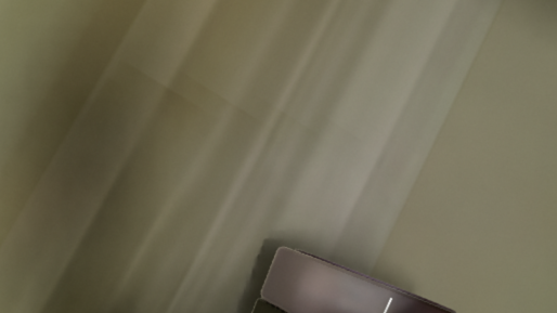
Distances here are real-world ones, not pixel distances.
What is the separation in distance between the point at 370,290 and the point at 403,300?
0.011 metres

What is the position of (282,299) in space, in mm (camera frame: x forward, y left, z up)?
(263, -1, -49)

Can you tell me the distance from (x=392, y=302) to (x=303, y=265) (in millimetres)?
32

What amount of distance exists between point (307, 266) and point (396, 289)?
30 mm

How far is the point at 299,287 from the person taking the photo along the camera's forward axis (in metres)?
0.256

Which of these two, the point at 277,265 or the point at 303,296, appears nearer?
the point at 303,296

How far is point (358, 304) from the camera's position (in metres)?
0.248

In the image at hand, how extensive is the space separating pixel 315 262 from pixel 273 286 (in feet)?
0.079

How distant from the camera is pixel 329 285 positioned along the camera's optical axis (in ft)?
0.827

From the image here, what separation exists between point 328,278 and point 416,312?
0.030m

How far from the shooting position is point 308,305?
0.253 metres

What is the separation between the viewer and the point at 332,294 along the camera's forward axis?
25.1 cm

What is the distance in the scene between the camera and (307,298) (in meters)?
0.253

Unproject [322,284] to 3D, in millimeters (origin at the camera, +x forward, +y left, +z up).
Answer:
(253, -14, -42)

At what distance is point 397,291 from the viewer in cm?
24.7

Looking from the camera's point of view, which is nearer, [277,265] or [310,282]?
[310,282]

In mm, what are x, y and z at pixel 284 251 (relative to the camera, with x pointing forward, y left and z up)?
(276, -2, -34)

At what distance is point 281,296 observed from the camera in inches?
10.41

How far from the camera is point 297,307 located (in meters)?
0.254
